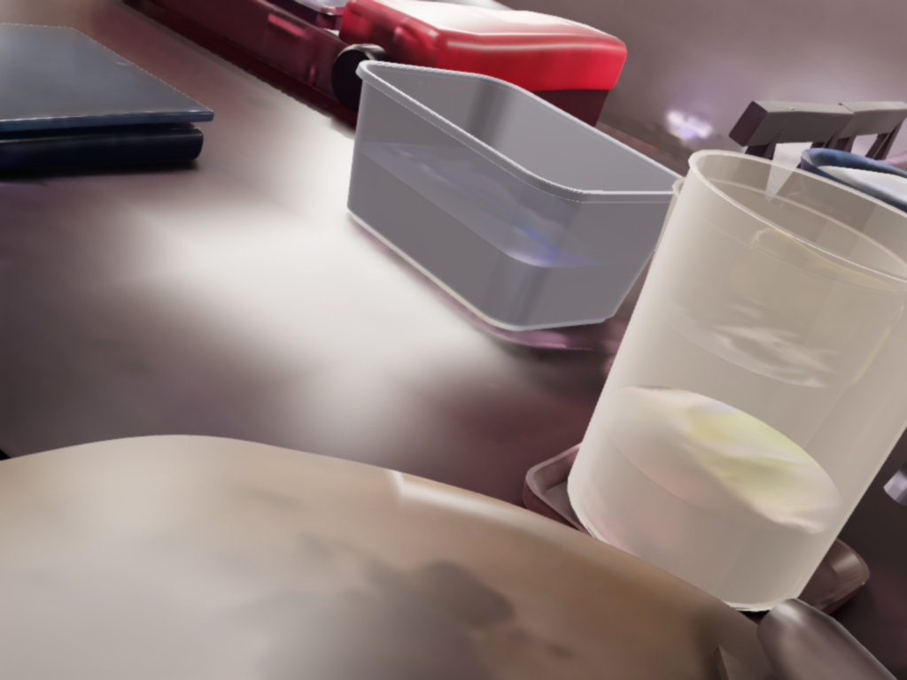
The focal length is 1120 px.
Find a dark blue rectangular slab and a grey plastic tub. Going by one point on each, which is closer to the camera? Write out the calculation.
Dark blue rectangular slab: at (107, 94), depth ≈ 52.6 cm
Grey plastic tub: at (515, 178), depth ≈ 46.6 cm
Comparison: 46.6 < 52.6
Answer: grey plastic tub
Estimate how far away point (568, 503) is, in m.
0.38
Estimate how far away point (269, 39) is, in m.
0.72
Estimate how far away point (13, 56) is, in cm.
53.6
